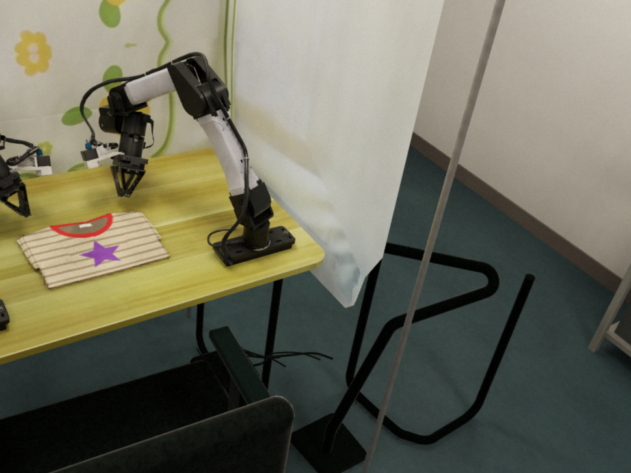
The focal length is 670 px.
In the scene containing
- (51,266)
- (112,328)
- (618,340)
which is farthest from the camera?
(618,340)

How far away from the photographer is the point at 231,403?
1.52 m

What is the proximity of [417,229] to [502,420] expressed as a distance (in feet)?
3.69

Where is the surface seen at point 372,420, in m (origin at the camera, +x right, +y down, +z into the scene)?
(0.189, 0.610, 2.203)

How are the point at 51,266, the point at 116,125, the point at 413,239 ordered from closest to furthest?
the point at 51,266 < the point at 116,125 < the point at 413,239

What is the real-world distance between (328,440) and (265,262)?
691mm

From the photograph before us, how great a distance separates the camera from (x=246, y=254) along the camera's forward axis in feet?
5.22

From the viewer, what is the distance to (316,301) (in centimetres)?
264.9

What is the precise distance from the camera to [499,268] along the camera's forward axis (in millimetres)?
2995

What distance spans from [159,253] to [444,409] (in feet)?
3.97

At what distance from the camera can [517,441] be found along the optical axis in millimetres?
2207

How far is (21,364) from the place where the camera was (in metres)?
2.21

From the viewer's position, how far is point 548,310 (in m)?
2.80

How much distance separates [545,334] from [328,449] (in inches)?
44.30

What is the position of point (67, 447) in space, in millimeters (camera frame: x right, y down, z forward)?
(-531, 453, 1459)

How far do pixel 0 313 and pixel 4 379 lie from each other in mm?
949

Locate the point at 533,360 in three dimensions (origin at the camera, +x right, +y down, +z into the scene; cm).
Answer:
(84.0, 47.7, 253.6)

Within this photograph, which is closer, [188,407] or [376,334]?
[188,407]

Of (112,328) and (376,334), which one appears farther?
(376,334)

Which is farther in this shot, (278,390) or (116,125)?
(278,390)

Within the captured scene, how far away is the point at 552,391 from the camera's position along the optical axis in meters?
2.41

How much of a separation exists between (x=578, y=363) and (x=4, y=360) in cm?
206.3

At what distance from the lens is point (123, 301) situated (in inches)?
56.79
